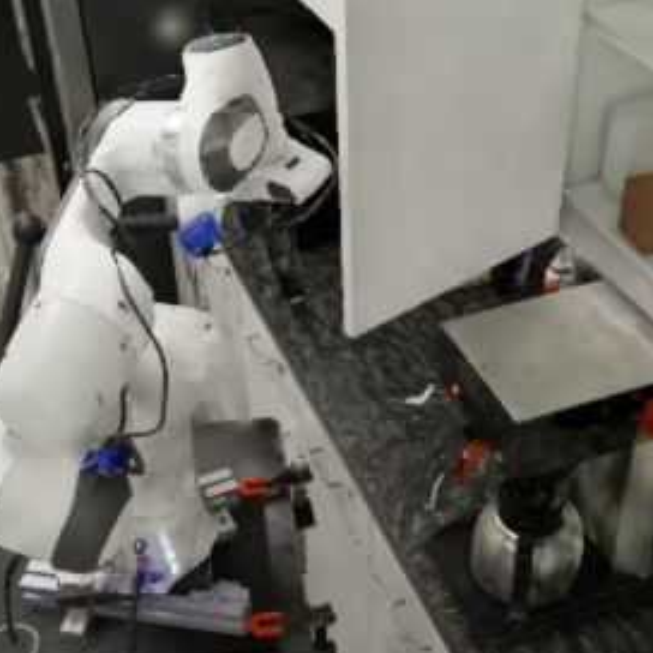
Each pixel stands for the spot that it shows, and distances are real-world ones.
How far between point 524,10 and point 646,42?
0.15 meters

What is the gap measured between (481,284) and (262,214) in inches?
46.74

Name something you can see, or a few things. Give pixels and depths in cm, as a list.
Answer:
- coffee maker (514, 385): 140.1 cm

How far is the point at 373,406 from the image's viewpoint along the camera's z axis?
204.6 centimetres

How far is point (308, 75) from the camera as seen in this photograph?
7.957 ft

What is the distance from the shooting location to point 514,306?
60.41 inches

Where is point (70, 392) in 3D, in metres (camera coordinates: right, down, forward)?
(-0.216, 0.056, 0.897)

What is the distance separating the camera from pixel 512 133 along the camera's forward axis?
4.859ft

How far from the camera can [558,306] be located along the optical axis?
153.0cm

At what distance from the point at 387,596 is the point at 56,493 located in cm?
113.1

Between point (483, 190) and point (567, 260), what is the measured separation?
0.65m

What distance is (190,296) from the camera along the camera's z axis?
10.666ft

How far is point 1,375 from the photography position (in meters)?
0.90

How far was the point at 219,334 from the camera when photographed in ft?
4.00

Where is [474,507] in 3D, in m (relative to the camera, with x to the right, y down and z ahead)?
(0.245, 0.304, 1.837)
